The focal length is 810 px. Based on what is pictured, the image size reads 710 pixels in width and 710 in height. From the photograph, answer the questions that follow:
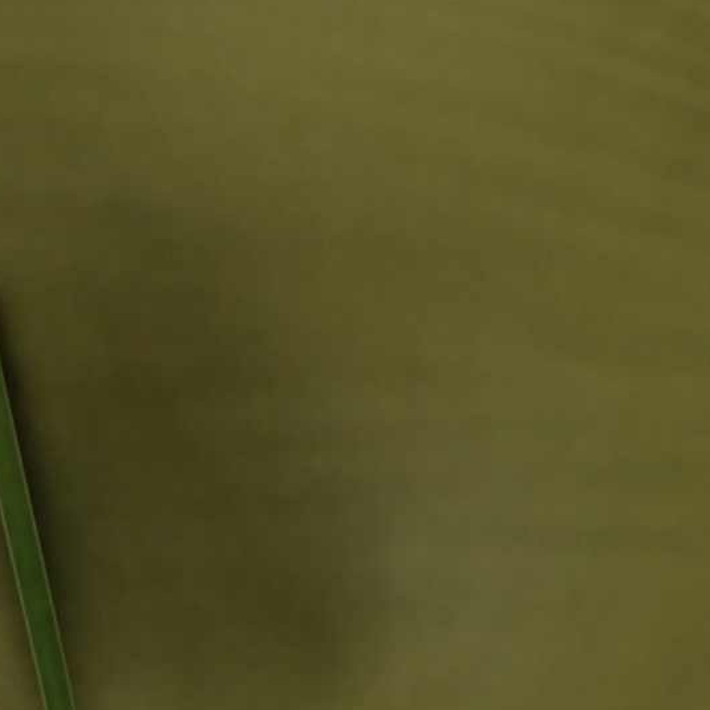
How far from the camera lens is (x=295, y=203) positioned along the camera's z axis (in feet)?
0.402

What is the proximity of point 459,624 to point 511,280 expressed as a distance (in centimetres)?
5.8

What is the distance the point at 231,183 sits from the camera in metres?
0.121

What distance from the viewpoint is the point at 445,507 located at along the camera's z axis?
0.427 ft

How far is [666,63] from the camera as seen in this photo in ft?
0.434

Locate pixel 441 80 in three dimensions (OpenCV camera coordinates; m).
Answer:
(0.015, -0.044, 0.125)

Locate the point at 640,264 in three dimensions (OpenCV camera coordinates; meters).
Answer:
(0.049, -0.017, 0.133)

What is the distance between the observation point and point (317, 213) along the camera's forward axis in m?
0.123

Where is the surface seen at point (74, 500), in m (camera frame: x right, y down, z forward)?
(-0.044, 0.022, 0.119)

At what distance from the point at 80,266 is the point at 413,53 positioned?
6.2cm

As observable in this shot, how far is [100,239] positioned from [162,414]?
2.9 centimetres

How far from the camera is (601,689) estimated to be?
0.454ft

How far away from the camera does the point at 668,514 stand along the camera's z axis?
13.8 centimetres

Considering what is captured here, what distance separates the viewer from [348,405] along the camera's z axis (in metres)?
0.126

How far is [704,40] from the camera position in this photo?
13.3cm

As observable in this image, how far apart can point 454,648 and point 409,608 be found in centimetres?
1.2
